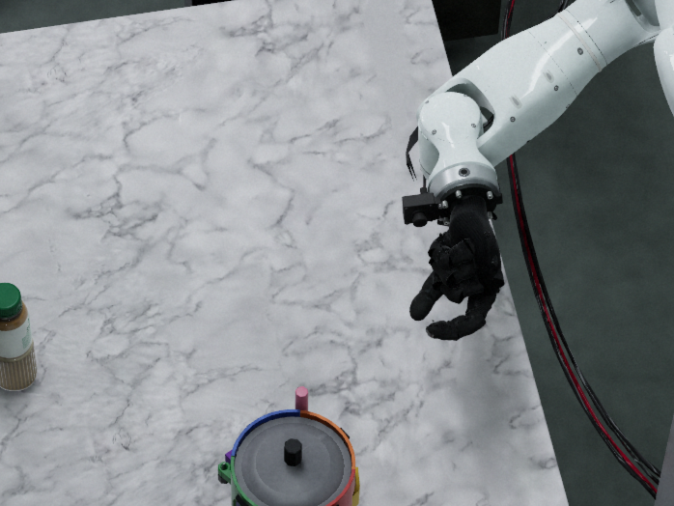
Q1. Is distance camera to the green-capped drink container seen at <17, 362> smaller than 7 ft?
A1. no

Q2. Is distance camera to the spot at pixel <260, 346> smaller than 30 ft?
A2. yes

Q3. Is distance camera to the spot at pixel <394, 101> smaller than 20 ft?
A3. yes

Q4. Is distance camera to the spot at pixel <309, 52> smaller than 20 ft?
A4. yes

